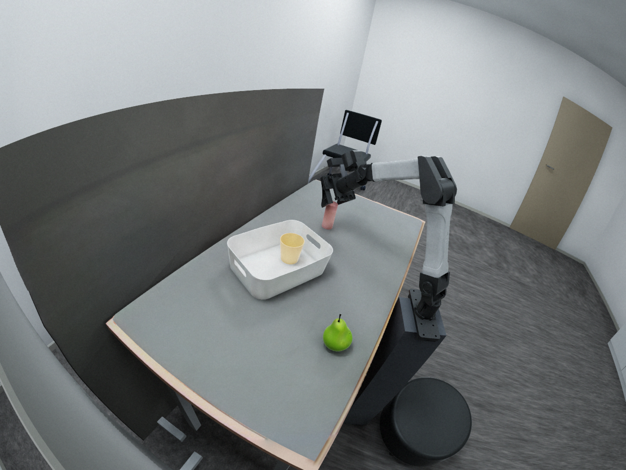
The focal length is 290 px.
Input: Distance of the spot at x=498, y=423 relative to the white box at pixel x=246, y=247, in millimetres? Digits only.
Output: 1720
Input: Quick one: depth of the green pear at pixel x=332, y=336, in millimetres? Digits only.
Output: 640
Input: Give me the depth of the yellow container at pixel x=289, y=249. Measure in millimetres. Digits only.
Output: 864
Input: I need to know: is the chair at pixel x=314, y=171 nearer the camera than the white box at pixel x=246, y=247 is? Return a boolean.
Output: false
